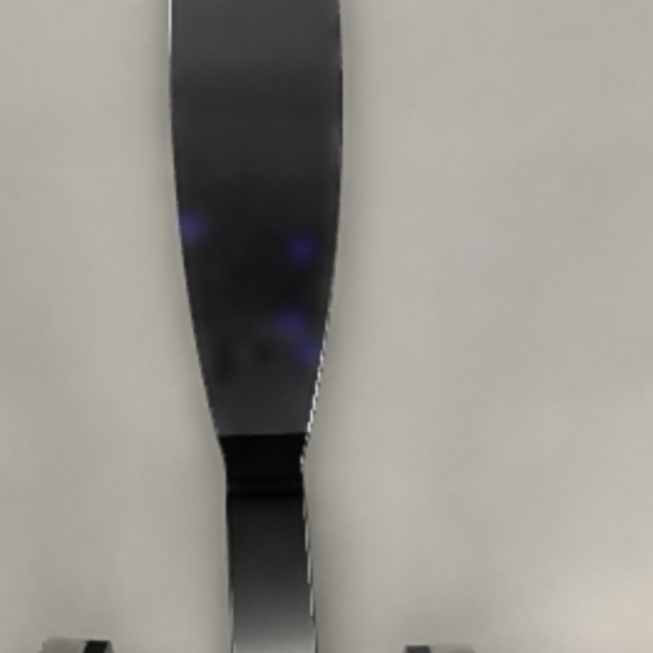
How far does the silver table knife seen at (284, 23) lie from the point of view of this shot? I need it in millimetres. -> 66 millimetres.
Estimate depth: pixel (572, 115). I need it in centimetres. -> 7 centimetres.
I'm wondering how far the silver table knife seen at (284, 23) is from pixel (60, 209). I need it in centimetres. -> 3 centimetres.
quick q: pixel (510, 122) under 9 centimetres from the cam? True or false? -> True.
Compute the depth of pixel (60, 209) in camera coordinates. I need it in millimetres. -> 70 millimetres.
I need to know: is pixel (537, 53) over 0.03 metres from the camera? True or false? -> True.
